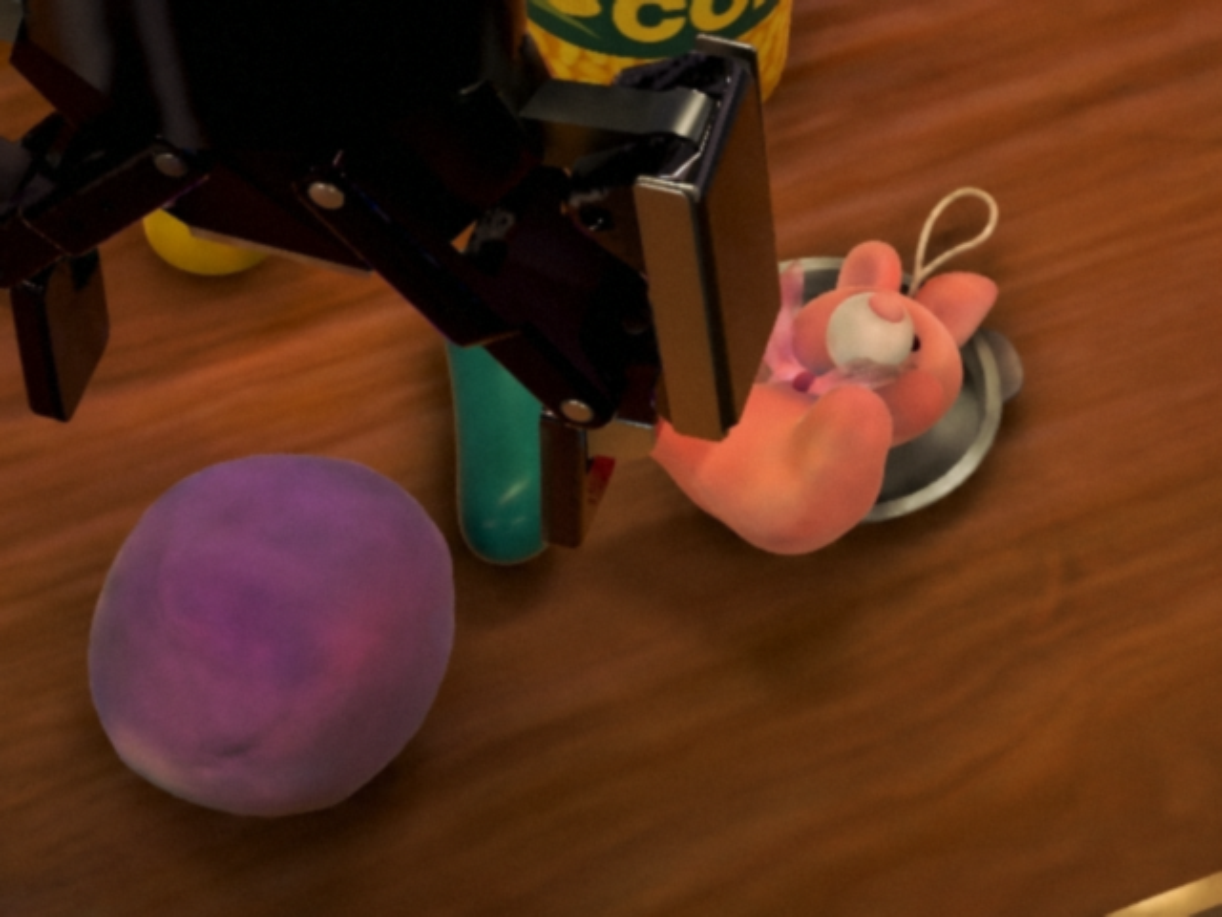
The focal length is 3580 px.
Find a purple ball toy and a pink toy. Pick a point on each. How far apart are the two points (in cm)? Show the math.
Purple ball toy: pixel (325, 574), depth ~ 62.2 cm
Pink toy: pixel (873, 383), depth ~ 66.8 cm
Gap in the image plane ~ 10.4 cm
Depth gap = 66.8 - 62.2 = 4.6 cm
Distance = sqrt(gap in the image plane**2 + depth gap**2) = sqrt(10.4**2 + 4.6**2) = 11.4 cm
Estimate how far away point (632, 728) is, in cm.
67.0
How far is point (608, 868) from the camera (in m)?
0.652
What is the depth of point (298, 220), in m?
0.550
